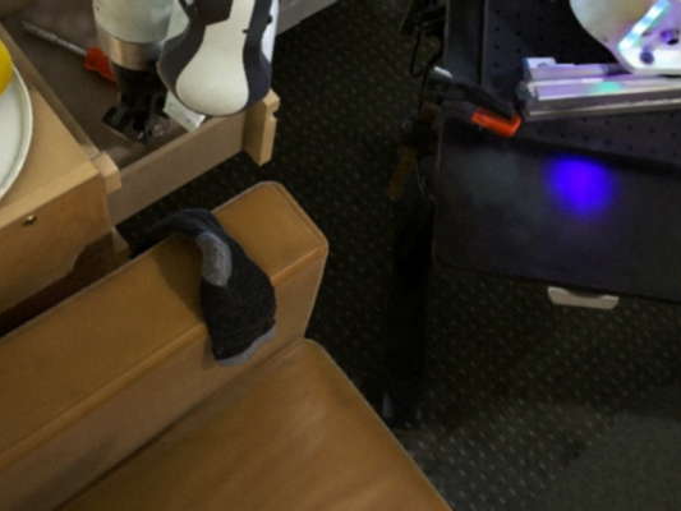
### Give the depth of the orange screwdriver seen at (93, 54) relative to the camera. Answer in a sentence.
Along the camera's viewing axis, the orange screwdriver seen at (93, 54) is 1.11 m out.

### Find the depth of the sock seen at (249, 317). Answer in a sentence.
The sock seen at (249, 317) has a depth from the camera of 0.89 m.

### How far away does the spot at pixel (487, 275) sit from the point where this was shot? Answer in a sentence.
Along the camera's viewing axis, the spot at pixel (487, 275) is 0.90 m out.

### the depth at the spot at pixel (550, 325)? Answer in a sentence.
The estimated depth of the spot at pixel (550, 325) from the camera is 1.69 m.

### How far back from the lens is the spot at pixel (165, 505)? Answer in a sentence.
From where the picture was taken, the spot at pixel (165, 505) is about 1.02 m away.

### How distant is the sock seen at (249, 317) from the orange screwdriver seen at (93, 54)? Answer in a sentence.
The real-world distance between the orange screwdriver seen at (93, 54) and the sock seen at (249, 317) is approximately 0.44 m.

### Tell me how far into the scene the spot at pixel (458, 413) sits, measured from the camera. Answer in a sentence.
Along the camera's viewing axis, the spot at pixel (458, 413) is 1.59 m out.

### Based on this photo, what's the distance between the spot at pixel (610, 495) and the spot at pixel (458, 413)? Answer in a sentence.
The straight-line distance between the spot at pixel (610, 495) and the spot at pixel (458, 413) is 0.31 m.

